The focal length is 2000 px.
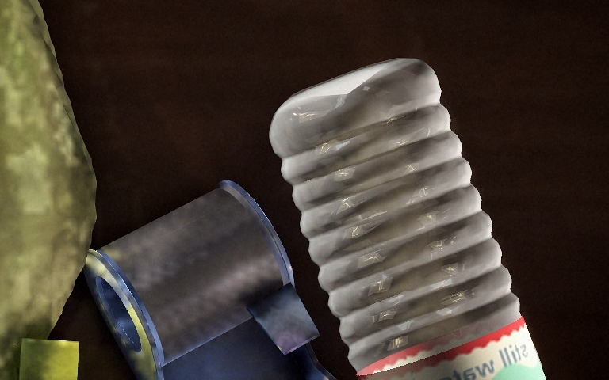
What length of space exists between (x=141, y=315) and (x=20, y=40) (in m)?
0.098

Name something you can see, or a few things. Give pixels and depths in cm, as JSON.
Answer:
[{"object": "clear water bottle", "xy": [373, 223], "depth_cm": 67.0}]

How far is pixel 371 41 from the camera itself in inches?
29.16

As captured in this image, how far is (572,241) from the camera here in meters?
0.755

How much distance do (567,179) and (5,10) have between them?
0.755 ft

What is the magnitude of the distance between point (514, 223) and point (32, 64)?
0.199m

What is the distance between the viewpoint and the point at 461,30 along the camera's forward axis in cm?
75.3

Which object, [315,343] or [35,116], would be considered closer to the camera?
[35,116]

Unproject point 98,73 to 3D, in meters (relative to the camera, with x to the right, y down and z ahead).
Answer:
(-0.073, -0.041, 0.707)

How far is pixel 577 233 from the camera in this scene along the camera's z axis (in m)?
0.756

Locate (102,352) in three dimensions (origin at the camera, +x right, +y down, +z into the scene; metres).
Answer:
(-0.070, 0.057, 0.694)

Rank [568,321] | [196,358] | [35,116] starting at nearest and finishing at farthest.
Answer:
1. [35,116]
2. [196,358]
3. [568,321]

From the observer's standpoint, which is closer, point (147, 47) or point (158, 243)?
point (158, 243)

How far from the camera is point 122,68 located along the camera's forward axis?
710 mm

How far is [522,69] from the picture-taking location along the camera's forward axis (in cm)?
75.8

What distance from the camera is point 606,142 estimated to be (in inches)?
30.13

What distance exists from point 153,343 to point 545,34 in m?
0.209

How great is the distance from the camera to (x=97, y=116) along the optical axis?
0.704 meters
